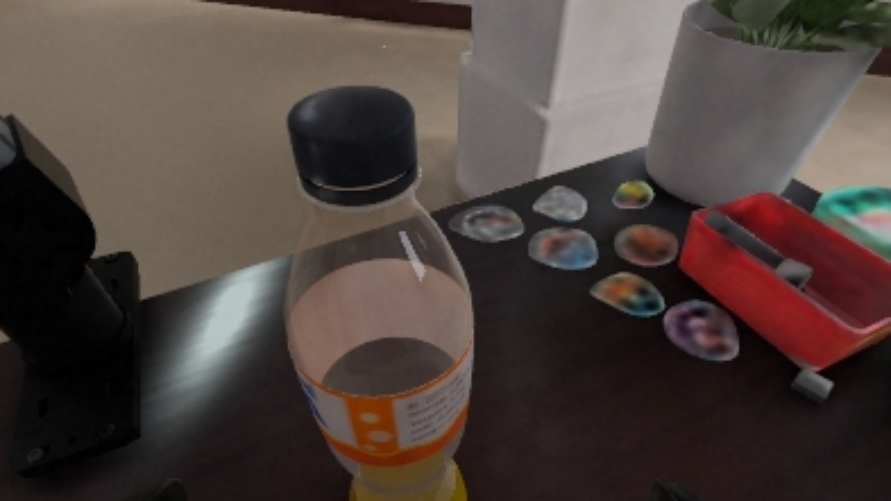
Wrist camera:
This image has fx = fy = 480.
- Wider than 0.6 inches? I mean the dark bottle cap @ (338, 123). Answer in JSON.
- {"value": true}
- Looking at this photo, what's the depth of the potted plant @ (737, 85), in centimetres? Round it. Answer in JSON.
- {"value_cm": 40}
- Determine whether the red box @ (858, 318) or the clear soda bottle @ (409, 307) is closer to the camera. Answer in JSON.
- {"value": "clear soda bottle"}
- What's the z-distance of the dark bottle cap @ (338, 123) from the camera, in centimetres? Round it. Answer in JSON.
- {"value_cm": 10}
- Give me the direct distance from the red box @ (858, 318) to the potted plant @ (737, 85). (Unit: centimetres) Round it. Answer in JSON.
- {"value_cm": 21}
